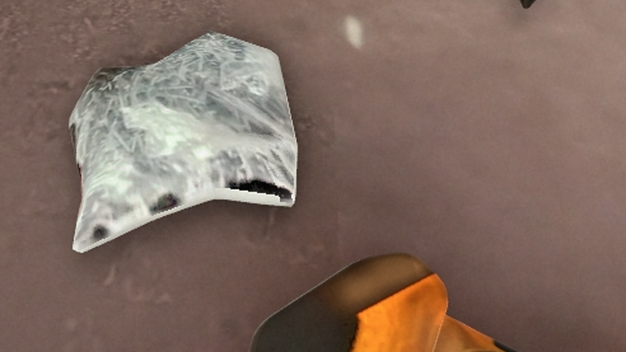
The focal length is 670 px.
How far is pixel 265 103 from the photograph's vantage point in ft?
1.345

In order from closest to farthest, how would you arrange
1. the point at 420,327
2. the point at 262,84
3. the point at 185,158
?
the point at 420,327 < the point at 185,158 < the point at 262,84

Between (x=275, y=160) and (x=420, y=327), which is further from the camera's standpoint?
(x=275, y=160)

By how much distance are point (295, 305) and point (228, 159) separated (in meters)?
0.101

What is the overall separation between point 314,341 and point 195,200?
0.108m

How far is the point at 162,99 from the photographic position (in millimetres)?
390

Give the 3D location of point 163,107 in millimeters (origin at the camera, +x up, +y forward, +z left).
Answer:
(41, 386, 89)

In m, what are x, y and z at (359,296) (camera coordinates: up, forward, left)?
(-0.056, 0.320, -0.020)

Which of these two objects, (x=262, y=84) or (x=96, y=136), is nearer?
(x=96, y=136)

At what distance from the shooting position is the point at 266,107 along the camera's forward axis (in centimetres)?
40.9

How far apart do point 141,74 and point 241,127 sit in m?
0.073

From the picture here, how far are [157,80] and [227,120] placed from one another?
0.171ft

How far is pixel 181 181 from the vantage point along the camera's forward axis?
0.363 metres

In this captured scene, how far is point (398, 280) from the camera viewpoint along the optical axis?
1.077ft

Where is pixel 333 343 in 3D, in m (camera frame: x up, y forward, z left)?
(-0.074, 0.306, -0.008)

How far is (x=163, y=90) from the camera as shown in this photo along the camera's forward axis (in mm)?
394

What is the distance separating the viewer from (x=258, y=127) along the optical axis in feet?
1.299

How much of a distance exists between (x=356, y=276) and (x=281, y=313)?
0.041 m

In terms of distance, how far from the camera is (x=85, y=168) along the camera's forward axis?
1.189 feet

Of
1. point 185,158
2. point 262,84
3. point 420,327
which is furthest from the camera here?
point 262,84

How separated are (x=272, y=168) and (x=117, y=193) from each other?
89 mm

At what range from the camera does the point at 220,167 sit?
0.374 meters
